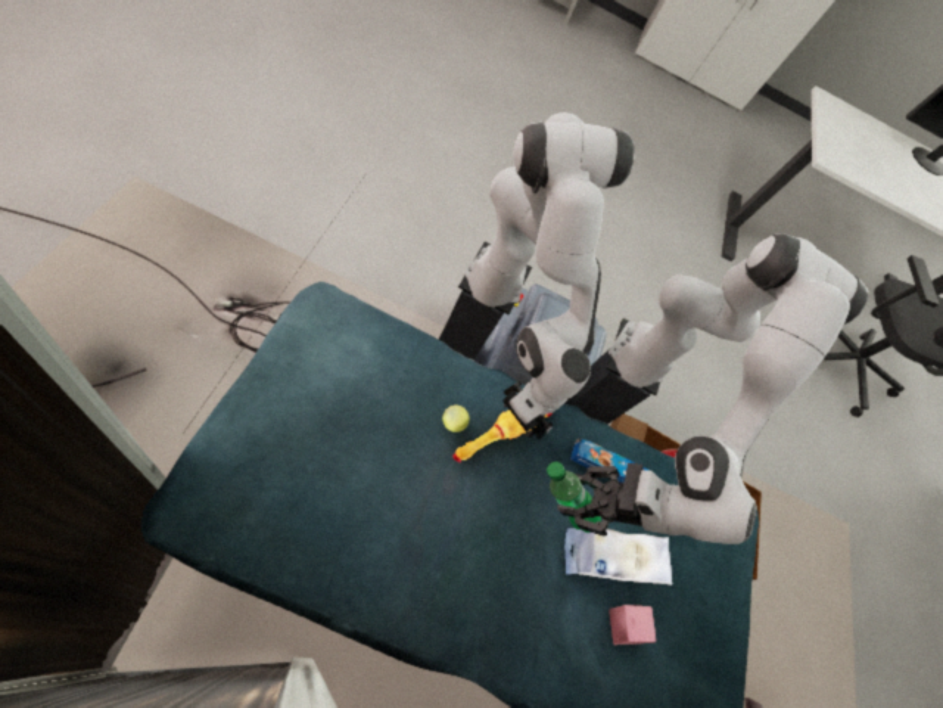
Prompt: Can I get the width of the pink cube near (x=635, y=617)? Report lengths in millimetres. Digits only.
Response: 95

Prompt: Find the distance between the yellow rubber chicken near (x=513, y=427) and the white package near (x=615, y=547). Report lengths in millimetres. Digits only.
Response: 364

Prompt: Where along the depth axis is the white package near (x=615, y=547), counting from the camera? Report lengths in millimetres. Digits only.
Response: 1191

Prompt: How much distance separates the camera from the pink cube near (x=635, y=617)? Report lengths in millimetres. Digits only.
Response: 1168

